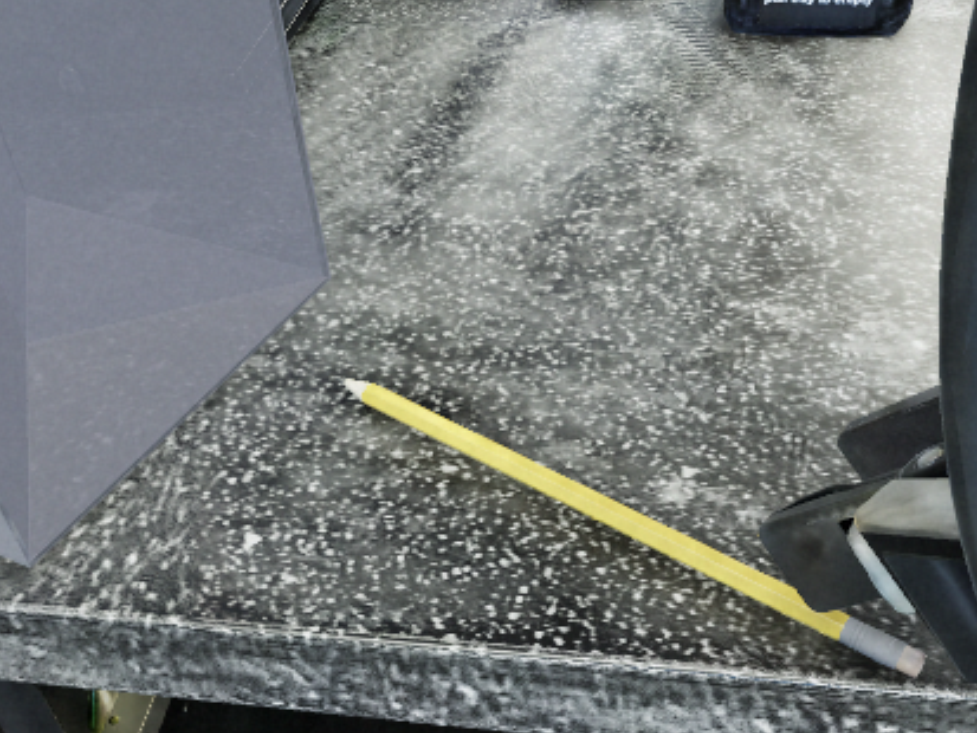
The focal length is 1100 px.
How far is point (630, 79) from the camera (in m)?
0.503
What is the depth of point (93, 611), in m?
0.289
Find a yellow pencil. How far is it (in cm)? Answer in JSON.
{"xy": [687, 547], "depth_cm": 28.5}
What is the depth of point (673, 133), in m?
0.463
